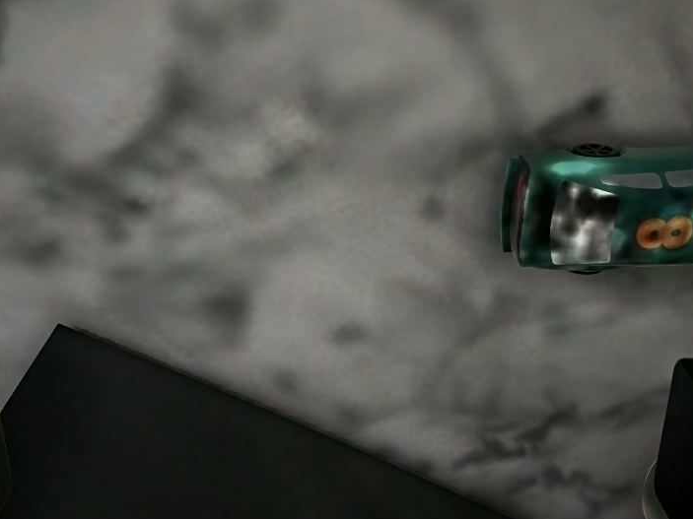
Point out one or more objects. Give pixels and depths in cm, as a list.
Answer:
- small green toy car (557, 195): 15.5 cm

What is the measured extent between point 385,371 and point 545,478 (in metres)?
0.06

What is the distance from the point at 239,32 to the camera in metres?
0.15

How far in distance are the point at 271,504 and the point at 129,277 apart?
0.200 ft

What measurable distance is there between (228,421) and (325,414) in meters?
0.03

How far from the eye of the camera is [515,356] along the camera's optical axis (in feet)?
0.62

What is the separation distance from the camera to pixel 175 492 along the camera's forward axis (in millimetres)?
157

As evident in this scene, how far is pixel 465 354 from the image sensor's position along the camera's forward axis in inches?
7.46

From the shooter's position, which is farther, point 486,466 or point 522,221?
point 486,466

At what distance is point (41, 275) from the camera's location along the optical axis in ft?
0.58

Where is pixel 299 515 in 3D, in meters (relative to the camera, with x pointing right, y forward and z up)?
(-0.010, 0.169, -0.057)

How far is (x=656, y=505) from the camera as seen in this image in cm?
19.8

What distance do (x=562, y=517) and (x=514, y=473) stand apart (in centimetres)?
2.3

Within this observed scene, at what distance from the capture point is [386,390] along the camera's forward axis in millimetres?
194

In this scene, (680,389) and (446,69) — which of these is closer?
(680,389)

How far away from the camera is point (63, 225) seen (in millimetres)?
171

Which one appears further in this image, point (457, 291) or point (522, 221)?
point (457, 291)

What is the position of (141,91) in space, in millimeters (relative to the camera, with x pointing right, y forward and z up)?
(-43, 157, 35)
